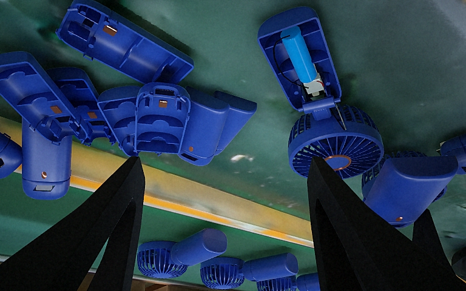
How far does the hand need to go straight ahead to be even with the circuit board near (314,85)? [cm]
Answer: 14.9 cm
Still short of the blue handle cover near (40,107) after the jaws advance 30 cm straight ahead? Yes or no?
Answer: no
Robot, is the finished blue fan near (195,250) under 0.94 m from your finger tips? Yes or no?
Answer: yes
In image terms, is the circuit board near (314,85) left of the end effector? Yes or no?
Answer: no
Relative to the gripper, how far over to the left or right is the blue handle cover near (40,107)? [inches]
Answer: 6.4 in to the left
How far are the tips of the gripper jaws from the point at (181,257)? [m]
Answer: 0.412 m
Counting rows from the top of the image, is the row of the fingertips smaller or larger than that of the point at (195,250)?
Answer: smaller
